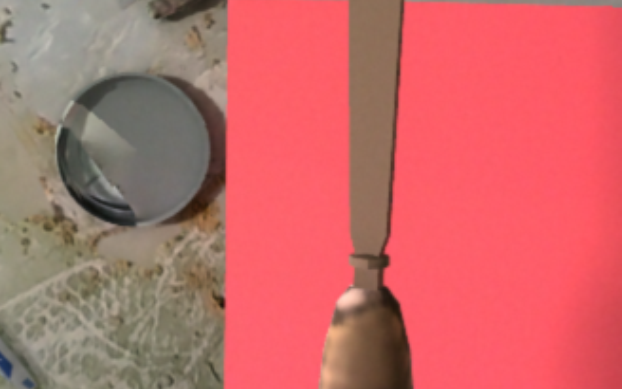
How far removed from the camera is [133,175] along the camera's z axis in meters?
0.782

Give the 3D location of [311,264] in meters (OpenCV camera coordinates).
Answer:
(0.001, 0.033, 0.312)

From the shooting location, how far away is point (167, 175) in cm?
78.0

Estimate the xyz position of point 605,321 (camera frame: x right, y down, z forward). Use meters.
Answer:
(0.140, 0.060, 0.307)

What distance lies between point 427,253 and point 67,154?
0.587m

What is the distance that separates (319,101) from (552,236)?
4.99 inches

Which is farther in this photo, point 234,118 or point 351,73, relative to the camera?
point 234,118

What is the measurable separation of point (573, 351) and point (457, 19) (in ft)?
0.545

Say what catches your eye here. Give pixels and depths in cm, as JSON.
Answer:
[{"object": "round grey tray", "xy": [148, 128], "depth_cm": 77.7}]

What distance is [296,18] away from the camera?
305 millimetres

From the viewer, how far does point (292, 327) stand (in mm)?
315

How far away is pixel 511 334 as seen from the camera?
31.0 centimetres

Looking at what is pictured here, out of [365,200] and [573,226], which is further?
[573,226]

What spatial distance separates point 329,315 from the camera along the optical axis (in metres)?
0.314

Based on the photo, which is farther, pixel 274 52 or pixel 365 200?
pixel 274 52

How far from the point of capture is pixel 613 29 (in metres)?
0.298

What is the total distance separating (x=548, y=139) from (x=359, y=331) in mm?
156

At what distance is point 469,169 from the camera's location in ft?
1.003
